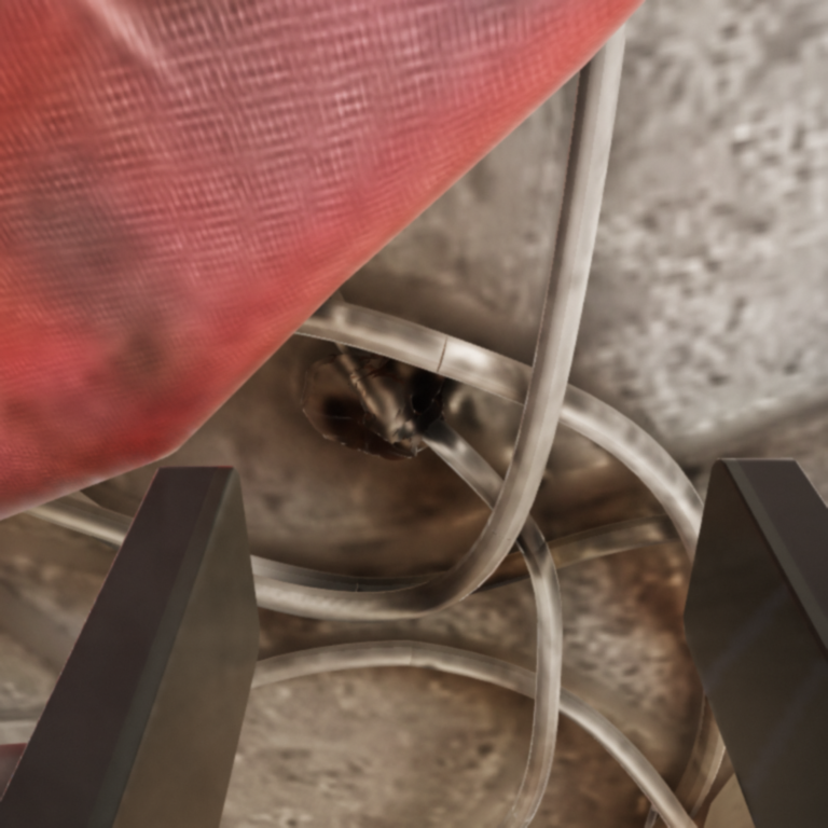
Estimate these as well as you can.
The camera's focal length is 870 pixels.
Is point 377,104 within 2 inches of the gripper's line of approach? Yes
Is the grey cable coil seen at 528,681 within 2 inches of the gripper's line of approach? No
Is point 141,419 within 1 inch of the gripper's line of approach? No
Is point 509,42 within 1 inch of the gripper's line of approach? No
From where this photo was taken, how far away is the grey cable coil seen at 528,681? (in inches) Leave out the unit. 8.6
Approach-axis distance from fingertips to point 509,42, please. (in inches) Leave out the unit. 0.8
Along the approach vector, what's the offset from the TCP to point 377,104? (in inches) Leave out the unit. 0.9
